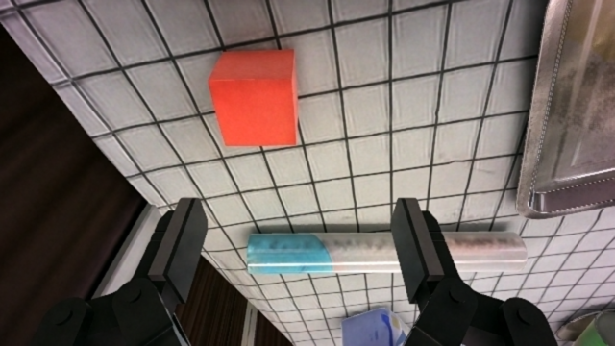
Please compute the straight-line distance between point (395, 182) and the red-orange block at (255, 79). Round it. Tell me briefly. roughly 18 centimeters
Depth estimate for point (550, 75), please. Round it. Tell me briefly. About 21 centimeters from the camera.
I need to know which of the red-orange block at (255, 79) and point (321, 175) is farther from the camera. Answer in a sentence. Point (321, 175) is deeper.
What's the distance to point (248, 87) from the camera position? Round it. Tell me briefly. Around 18 centimeters.
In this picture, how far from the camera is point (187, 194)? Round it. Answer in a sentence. Point (187, 194) sits about 30 centimeters away.
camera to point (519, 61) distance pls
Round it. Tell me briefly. Roughly 22 centimeters.
